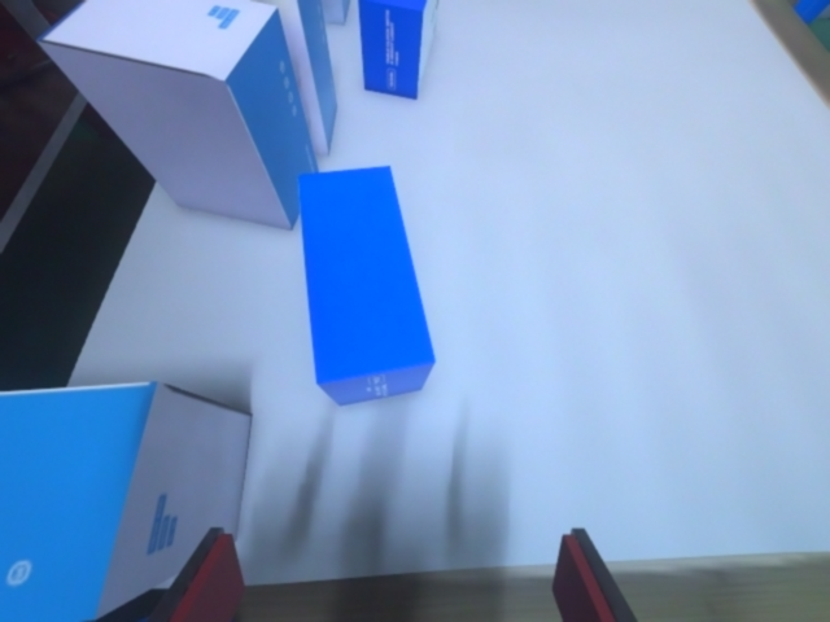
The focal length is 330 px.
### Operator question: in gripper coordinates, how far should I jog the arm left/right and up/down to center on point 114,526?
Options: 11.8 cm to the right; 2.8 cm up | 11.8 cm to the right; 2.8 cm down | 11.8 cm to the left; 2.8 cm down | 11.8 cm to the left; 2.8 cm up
11.8 cm to the left; 2.8 cm down

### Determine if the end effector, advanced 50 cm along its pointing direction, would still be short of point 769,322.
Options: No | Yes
No

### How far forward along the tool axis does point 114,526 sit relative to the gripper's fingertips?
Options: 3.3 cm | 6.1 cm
3.3 cm

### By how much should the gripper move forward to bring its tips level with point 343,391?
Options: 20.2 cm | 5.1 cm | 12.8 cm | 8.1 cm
12.8 cm

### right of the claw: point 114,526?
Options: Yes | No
No

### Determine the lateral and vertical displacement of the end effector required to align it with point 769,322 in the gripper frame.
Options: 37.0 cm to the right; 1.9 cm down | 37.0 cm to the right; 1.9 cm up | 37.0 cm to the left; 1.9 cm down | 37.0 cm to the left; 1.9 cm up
37.0 cm to the right; 1.9 cm down

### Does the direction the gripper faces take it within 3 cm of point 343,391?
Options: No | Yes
No

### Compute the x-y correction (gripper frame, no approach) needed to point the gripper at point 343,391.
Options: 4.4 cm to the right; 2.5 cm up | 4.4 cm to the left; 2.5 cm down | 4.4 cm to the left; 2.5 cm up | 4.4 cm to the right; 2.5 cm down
4.4 cm to the left; 2.5 cm down

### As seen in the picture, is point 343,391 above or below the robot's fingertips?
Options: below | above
above

